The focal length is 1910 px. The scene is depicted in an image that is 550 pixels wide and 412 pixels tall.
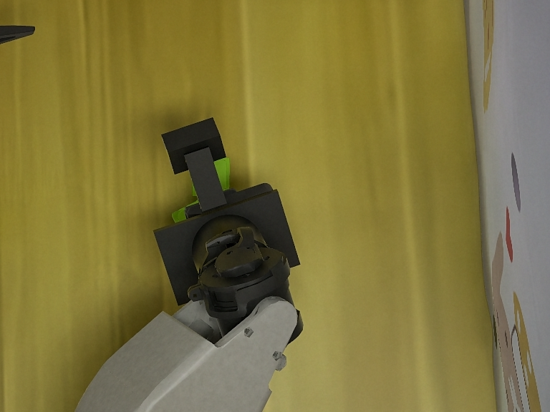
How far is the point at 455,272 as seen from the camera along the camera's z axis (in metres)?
1.67

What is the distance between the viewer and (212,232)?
1.47 m

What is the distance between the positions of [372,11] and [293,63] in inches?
3.30

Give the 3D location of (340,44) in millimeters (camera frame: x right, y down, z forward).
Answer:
(58, -142, 1685)

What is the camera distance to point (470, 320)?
1660mm

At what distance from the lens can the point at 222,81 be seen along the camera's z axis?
1677mm

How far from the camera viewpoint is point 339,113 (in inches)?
66.04

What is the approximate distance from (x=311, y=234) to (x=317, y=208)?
2.4 centimetres

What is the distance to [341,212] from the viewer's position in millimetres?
1667

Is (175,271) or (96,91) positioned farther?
(96,91)

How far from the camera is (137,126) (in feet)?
5.47

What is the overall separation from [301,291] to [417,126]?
178mm

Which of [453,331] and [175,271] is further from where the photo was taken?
[453,331]

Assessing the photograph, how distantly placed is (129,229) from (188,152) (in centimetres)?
21.9

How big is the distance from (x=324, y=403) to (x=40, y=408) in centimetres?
24.4

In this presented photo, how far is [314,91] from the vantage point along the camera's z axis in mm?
1679

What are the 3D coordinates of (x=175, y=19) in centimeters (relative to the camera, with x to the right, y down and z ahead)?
(-8.7, -16.4, 168.2)

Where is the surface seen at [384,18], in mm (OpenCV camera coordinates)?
(96, -166, 1689)

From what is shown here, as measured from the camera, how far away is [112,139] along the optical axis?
65.61 inches

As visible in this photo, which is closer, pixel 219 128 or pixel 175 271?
pixel 175 271

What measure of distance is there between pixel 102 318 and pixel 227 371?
1.086ft
